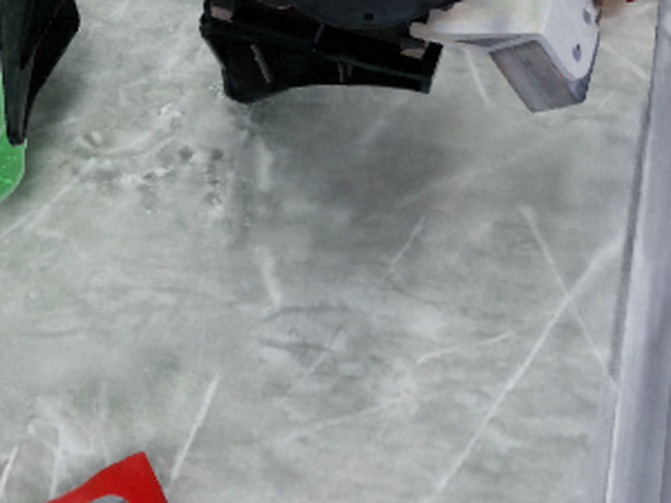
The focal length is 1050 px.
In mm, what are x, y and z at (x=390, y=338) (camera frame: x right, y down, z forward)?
(24, 39, 473)

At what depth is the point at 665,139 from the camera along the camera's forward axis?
0.530 metres

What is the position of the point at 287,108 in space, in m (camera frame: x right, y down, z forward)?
(-0.025, -0.073, 0.533)

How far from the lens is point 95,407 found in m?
0.455

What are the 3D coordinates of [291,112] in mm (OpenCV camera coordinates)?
(-22, -70, 532)

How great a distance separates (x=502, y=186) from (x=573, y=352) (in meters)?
0.089

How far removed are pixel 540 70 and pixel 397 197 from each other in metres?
0.117

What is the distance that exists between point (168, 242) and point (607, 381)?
208 millimetres

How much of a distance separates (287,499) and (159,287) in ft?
0.379

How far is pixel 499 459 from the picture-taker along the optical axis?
0.447m

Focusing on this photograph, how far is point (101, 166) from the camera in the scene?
1.691ft

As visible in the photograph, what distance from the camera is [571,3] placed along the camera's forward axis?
1.351 ft

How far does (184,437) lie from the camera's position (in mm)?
449

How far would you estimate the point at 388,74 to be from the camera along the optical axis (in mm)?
430

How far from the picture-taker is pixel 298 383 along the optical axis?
0.462 meters

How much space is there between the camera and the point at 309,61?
0.469m

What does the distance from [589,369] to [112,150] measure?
0.250m
